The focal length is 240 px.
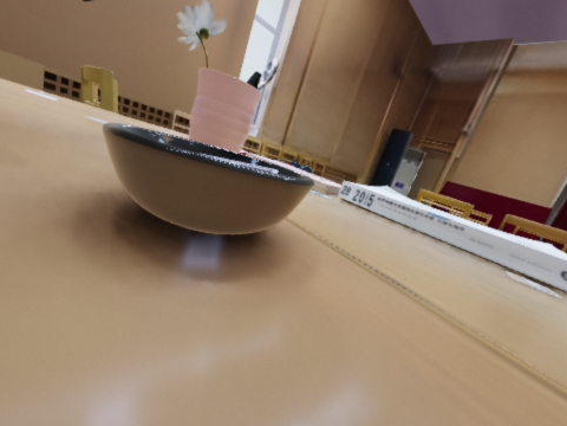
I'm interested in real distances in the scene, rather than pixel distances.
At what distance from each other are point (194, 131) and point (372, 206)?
0.871ft

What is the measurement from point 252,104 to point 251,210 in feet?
0.816

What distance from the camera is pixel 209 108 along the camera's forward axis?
0.271 m

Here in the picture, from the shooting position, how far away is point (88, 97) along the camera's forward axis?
46.56 inches

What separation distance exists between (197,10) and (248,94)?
0.367ft

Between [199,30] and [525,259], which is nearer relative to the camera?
[525,259]

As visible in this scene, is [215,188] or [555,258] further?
[555,258]

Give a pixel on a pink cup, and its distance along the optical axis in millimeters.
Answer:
(214, 103), 270 millimeters

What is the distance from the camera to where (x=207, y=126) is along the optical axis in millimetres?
275

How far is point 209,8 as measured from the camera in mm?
274

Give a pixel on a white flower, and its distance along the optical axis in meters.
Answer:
(197, 31), 0.286 meters

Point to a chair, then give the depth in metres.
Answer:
(108, 85), 0.955 metres

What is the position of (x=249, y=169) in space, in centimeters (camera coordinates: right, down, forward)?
(-1.0, -1.3, 7.3)

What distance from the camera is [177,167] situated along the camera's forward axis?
0.069 m

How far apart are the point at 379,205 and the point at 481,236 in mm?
120

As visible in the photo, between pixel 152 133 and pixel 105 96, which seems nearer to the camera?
pixel 152 133

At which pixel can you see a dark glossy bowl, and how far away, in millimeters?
(227, 206), 78 millimeters

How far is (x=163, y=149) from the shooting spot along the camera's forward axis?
0.221ft

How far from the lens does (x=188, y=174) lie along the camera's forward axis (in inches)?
2.75

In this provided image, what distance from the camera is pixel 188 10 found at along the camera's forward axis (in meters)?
0.274

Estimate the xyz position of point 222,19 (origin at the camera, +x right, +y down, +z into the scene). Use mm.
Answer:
(-72, -227, 279)

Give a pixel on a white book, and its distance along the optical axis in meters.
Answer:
[437,221], 0.304 meters
